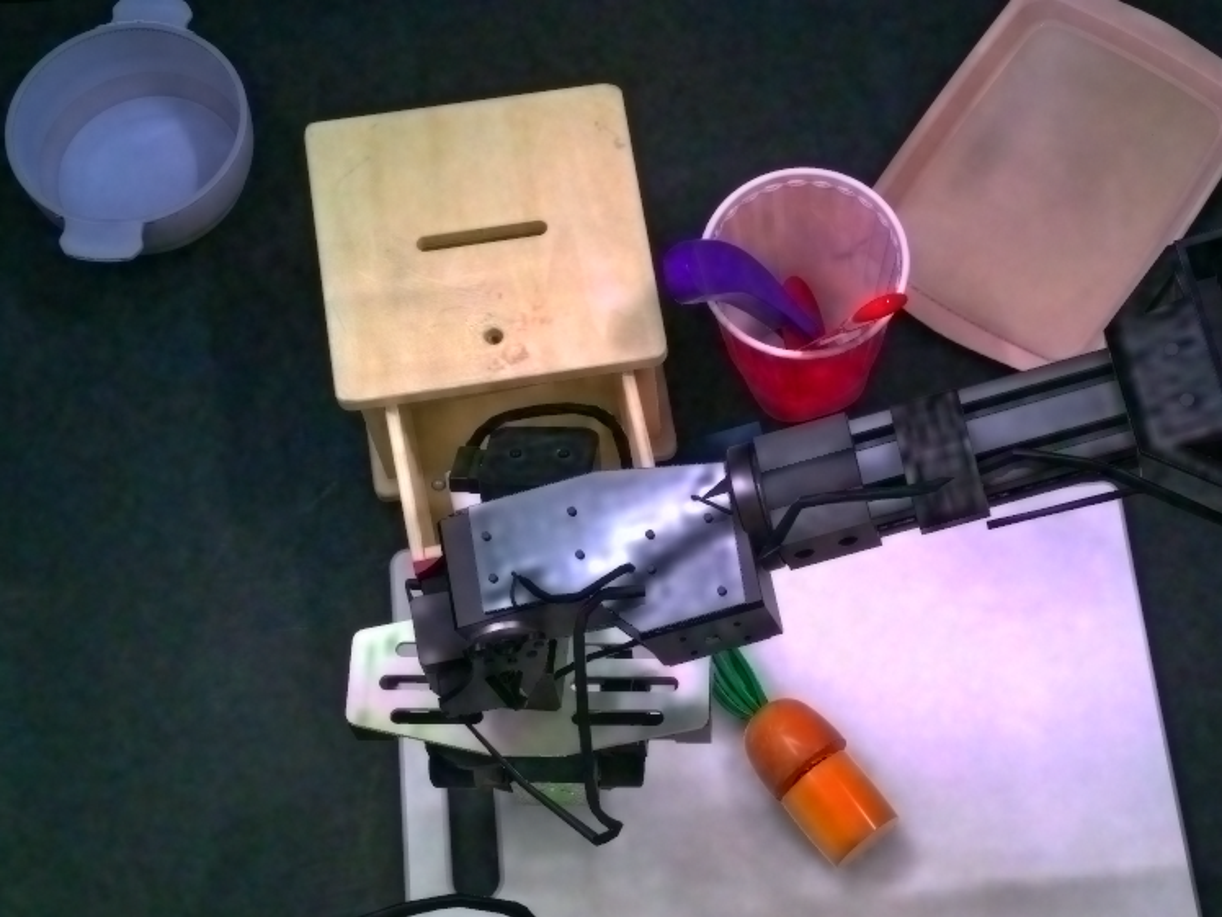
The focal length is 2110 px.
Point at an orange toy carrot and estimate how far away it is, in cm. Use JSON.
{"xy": [781, 731], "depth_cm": 95.7}
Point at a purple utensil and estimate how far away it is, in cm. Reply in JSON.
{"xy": [770, 304], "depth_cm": 99.1}
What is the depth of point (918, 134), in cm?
111.2
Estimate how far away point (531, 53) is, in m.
1.14
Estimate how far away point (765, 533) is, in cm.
73.7
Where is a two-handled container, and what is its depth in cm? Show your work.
Location: (165, 175)
Opposite edges: (39, 207), (233, 65)
Size in the image = √((233 − 39)² + (207 − 65)²) = 240 px
Actual size ≈ 12.0 cm
Distance from the camera = focal length × actual size / size in the image = 2110 × 12.0 / 240 = 105.5 cm
